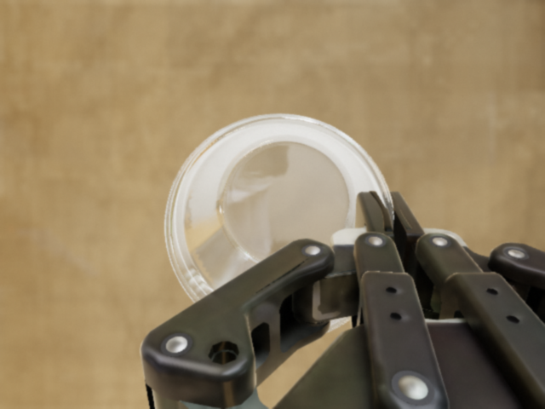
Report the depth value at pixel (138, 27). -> Estimated at 0.220 metres.
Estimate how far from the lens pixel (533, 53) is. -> Estimated at 0.204 metres.
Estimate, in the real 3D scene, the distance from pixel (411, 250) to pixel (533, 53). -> Just about 0.138 metres.
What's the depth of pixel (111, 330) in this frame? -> Maybe 0.250 metres.
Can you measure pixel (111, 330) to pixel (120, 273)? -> Close to 0.036 metres.
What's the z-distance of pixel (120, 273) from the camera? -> I'd say 0.243 metres.
